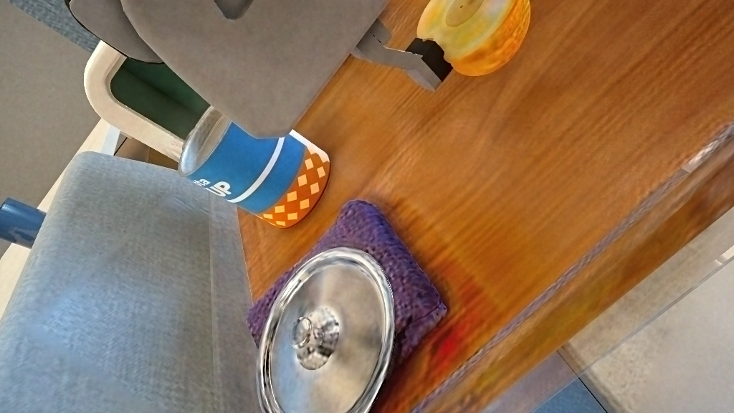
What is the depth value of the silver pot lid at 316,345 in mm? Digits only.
222
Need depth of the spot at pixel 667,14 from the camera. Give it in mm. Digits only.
189
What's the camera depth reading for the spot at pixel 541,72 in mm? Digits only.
224
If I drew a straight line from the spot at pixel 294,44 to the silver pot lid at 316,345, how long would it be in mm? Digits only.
141
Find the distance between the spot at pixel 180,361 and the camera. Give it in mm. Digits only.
346
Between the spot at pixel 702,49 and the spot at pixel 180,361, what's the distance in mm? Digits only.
371
